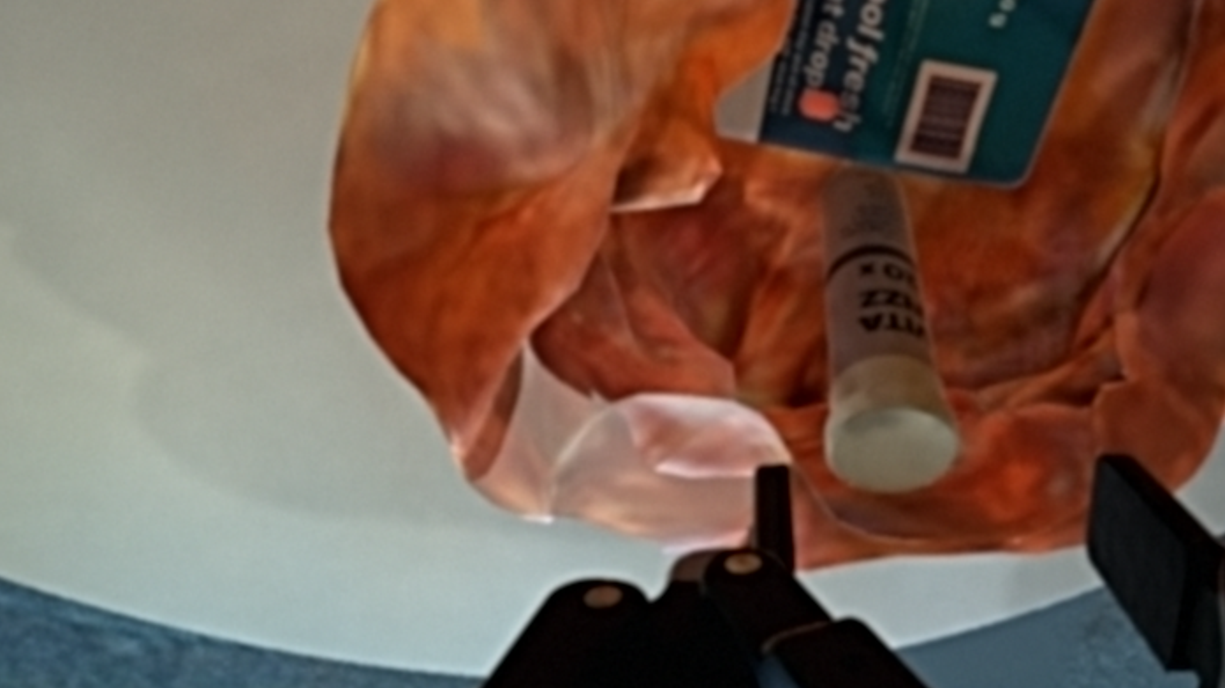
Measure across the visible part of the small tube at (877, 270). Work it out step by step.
Physical span: about 2.7 cm
Edge pixels: (824, 277), (916, 265)
Span in pixels = sqrt((916 - 824)^2 + (277 - 265)^2) = 93 px
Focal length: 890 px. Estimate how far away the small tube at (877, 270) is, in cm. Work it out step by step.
Depth = focal length * physical span / span in pixels = 890 * 2.7 / 93 = 25.8 cm
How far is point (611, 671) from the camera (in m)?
0.107
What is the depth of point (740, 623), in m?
0.108
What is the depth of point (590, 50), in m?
0.149
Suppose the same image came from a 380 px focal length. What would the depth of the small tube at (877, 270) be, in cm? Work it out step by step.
Depth = focal length * physical span / span in pixels = 380 * 2.7 / 93 = 11.0 cm
